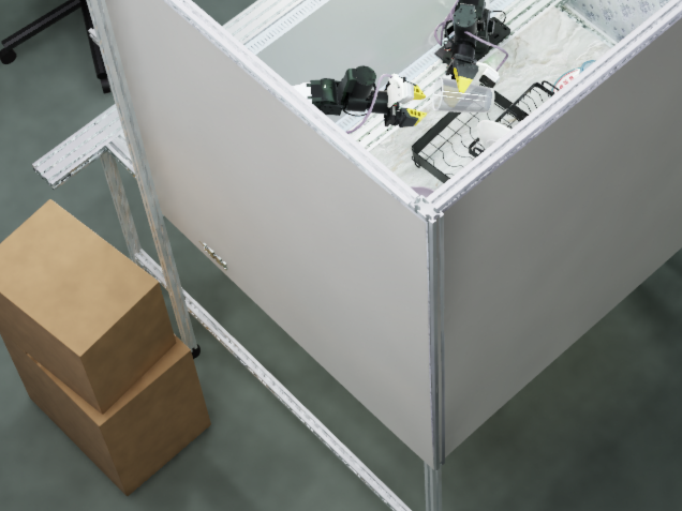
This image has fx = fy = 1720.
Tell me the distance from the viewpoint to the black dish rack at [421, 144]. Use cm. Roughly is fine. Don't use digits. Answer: Four hundred forty-two centimetres
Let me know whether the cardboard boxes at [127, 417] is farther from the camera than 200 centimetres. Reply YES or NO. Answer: YES
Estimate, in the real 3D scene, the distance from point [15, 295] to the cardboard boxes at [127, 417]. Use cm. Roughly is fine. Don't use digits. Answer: Forty-seven centimetres
